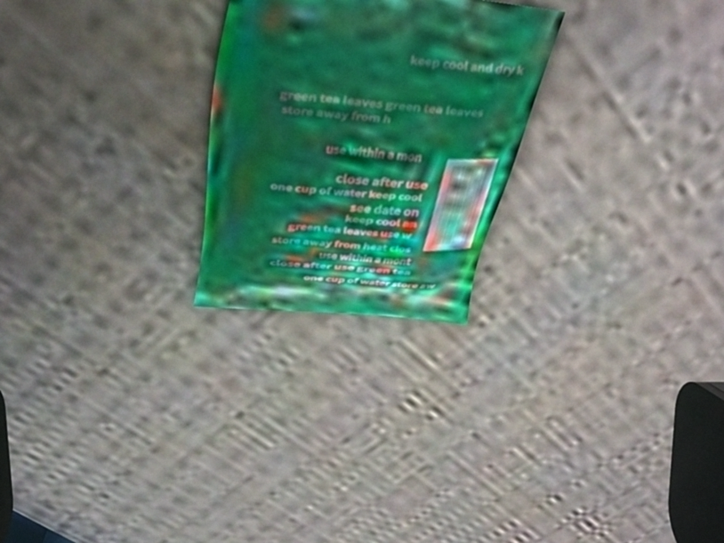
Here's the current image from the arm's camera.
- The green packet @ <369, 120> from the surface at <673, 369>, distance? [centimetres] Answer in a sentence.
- I get 14.6 cm.
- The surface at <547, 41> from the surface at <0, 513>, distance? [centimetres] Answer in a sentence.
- I get 15.2 cm.
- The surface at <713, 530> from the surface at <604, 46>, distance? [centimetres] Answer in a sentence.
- I get 13.2 cm.
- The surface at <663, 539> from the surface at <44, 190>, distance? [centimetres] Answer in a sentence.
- I get 27.7 cm.
